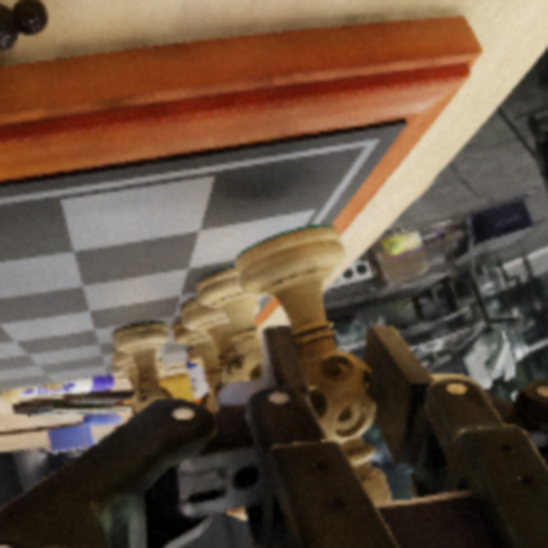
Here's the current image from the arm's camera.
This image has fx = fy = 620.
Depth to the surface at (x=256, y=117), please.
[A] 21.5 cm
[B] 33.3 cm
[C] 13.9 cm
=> [C] 13.9 cm
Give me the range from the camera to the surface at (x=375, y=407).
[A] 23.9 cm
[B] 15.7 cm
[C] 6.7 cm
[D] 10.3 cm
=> [B] 15.7 cm
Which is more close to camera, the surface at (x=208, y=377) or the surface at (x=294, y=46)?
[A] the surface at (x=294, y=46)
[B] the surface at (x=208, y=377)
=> [A] the surface at (x=294, y=46)
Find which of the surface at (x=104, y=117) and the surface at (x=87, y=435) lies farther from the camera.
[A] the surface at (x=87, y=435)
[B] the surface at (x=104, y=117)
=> [A] the surface at (x=87, y=435)
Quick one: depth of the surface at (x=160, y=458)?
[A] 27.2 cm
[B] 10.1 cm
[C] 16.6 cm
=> [B] 10.1 cm
